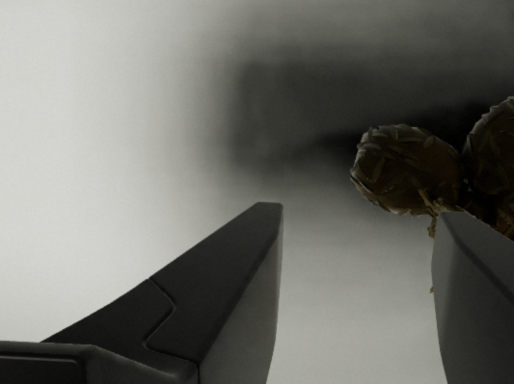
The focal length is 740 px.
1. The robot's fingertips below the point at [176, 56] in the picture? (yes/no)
Yes
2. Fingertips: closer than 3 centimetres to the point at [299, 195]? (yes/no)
No
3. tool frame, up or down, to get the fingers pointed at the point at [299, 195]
Down
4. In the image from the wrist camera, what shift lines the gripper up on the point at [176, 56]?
4.2 centimetres left and 0.7 centimetres up
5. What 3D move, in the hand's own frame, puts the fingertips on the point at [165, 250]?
4.7 centimetres left, 4.2 centimetres down and 6.8 centimetres forward
